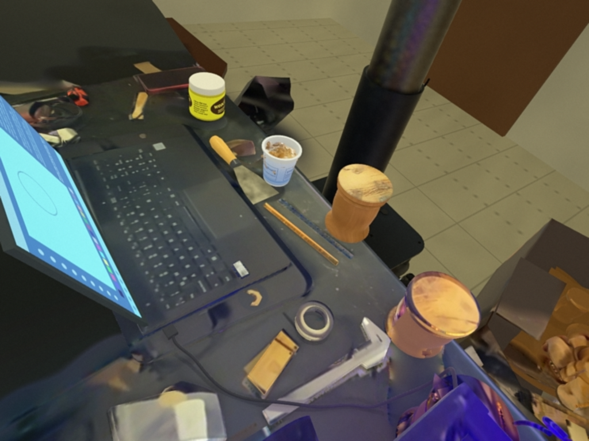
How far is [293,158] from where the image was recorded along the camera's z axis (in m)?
0.634

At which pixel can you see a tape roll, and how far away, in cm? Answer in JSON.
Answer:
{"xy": [302, 328], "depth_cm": 48.4}

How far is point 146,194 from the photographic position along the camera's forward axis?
0.583m

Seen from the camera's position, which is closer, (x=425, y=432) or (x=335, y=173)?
(x=425, y=432)

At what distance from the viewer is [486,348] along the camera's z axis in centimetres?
101.9

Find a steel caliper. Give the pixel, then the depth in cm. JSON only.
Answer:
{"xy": [367, 357], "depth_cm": 48.5}

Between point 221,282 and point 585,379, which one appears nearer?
point 221,282

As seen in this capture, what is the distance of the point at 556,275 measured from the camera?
4.853 feet

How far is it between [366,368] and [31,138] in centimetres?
55.6

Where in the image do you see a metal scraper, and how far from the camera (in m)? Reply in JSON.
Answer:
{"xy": [252, 186], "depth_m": 0.669}

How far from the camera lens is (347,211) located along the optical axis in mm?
578

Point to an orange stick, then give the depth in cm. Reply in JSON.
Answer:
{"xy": [266, 205], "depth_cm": 64.0}

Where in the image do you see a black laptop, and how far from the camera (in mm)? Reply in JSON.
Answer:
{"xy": [187, 231], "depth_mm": 550}

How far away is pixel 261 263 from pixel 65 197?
274mm

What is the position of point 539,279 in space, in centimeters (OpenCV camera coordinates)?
(81.2, 19.7, 116.6)

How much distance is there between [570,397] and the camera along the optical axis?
1044 mm

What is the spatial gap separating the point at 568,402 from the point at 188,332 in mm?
1199

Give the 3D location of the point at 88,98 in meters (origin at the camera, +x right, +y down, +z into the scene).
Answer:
(-0.440, -0.261, 0.751)

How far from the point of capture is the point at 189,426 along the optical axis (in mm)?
387

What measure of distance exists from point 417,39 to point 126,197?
0.654 meters

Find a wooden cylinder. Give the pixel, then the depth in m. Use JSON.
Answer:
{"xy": [349, 198], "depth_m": 0.552}

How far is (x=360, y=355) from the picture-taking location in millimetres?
485

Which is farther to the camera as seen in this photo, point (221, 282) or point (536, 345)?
point (536, 345)
